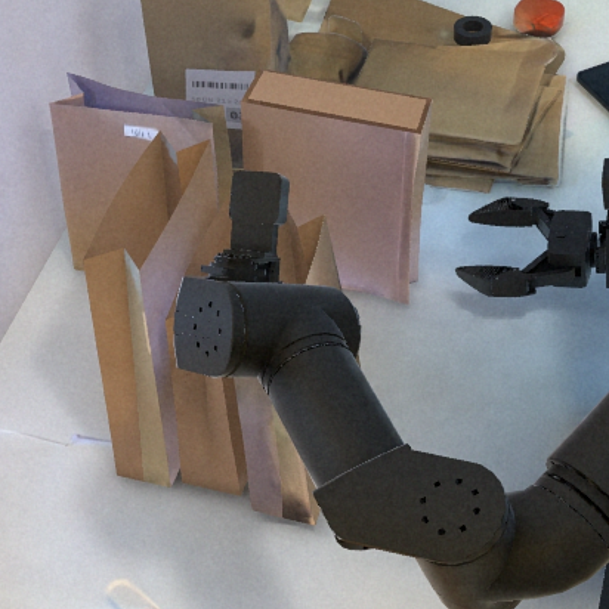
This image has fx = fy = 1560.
Q1. I'd like the distance from the camera to the flat brown paper bag at 472,182. Report lengths in m. Answer in JSON.
A1. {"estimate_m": 2.11}

Q2. What is the distance between the camera and pixel 299,336? Report lengths in m. Answer in JSON.
A2. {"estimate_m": 1.22}

Q3. Is pixel 266,120 or pixel 195,356 the nearer one? Answer in JSON.
A3. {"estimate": "pixel 195,356"}

Q4. Quick one: pixel 327,515 or pixel 107,133, which is farther out from the camera? Answer in JSON.
A4. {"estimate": "pixel 107,133"}

